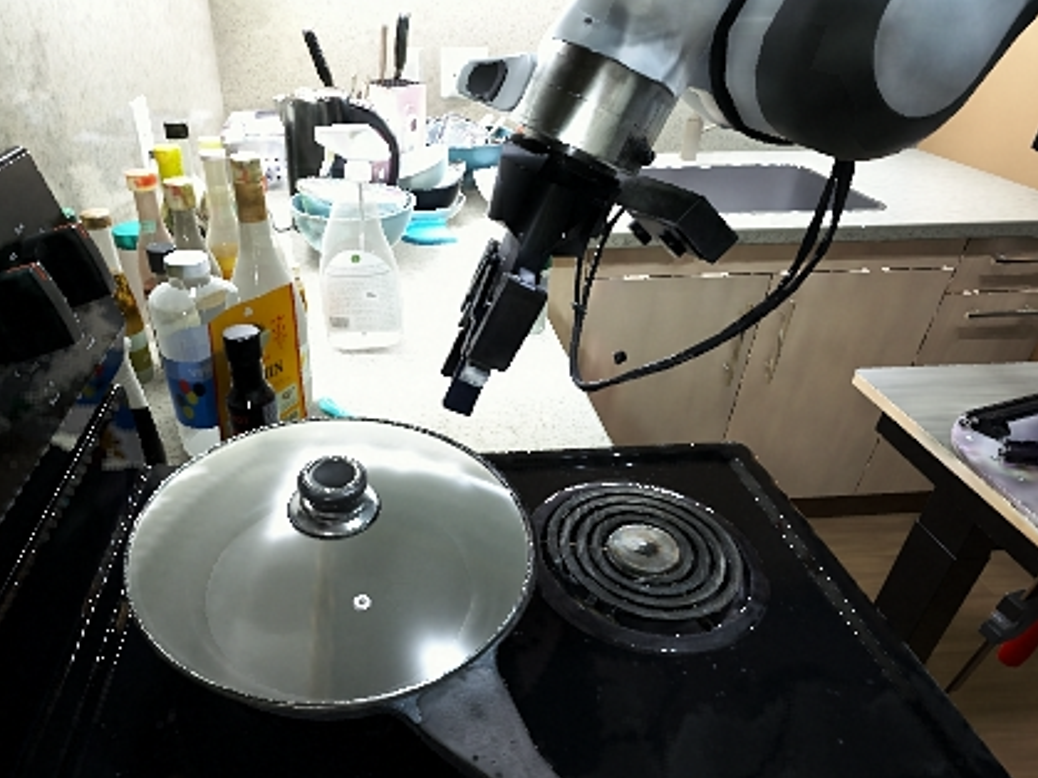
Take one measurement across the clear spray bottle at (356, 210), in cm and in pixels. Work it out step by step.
Physical span ~ 27.4 cm
Endpoints: (351, 126), (364, 346)
Apparent span = sqrt((364 - 351)**2 + (346 - 126)**2) = 220 px
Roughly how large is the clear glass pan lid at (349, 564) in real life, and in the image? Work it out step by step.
Physical span ~ 25.8 cm
Endpoints: (121, 564), (532, 564)
Apparent span = 532 - 121 = 411 px
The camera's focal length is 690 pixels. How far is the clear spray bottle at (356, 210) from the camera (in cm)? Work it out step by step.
Depth = focal length * physical span / apparent span = 690 * 27.4 / 220 = 85.9 cm
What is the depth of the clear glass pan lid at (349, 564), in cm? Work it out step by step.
Depth = focal length * physical span / apparent span = 690 * 25.8 / 411 = 43.3 cm
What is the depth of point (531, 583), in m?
0.441
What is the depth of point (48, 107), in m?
0.774
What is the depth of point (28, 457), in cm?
39.6
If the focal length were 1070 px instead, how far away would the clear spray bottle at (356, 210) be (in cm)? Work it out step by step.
Depth = focal length * physical span / apparent span = 1070 * 27.4 / 220 = 133.3 cm
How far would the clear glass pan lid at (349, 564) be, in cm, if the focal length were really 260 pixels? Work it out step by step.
Depth = focal length * physical span / apparent span = 260 * 25.8 / 411 = 16.3 cm
